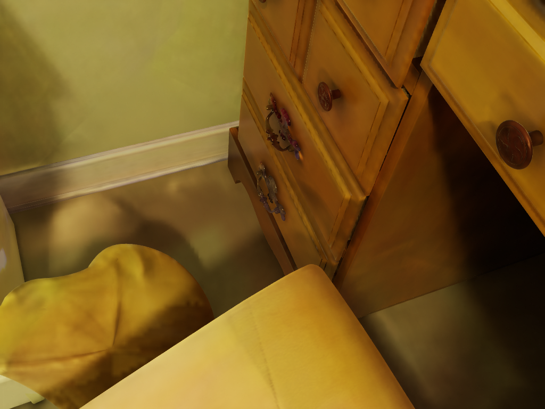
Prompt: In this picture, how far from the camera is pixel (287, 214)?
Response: 88.4 centimeters

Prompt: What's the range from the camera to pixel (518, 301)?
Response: 108.1 centimeters

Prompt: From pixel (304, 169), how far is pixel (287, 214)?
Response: 13.7 centimeters

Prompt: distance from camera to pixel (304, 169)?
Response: 76.3 centimeters

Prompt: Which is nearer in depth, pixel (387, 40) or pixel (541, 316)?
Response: pixel (387, 40)

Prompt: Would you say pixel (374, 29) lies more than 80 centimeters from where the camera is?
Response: no

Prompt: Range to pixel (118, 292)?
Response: 71.5 centimeters

